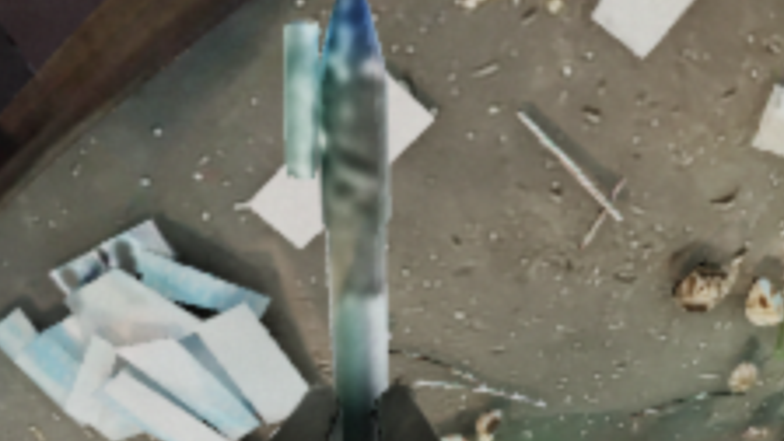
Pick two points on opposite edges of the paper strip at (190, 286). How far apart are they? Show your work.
True size ≈ 4.0 cm
Edges: (140, 267), (262, 314)
Size in the image = √((262 - 140)² + (314 - 267)²) = 131 px
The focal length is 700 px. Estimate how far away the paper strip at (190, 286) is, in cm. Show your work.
Distance from the camera = focal length · true size / size in the image = 700 · 4.0 / 131 = 21.4 cm
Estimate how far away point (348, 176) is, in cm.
8.9
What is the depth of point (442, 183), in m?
0.199
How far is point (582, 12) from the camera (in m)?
0.180
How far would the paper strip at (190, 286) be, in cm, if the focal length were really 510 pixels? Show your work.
Distance from the camera = focal length · true size / size in the image = 510 · 4.0 / 131 = 15.6 cm
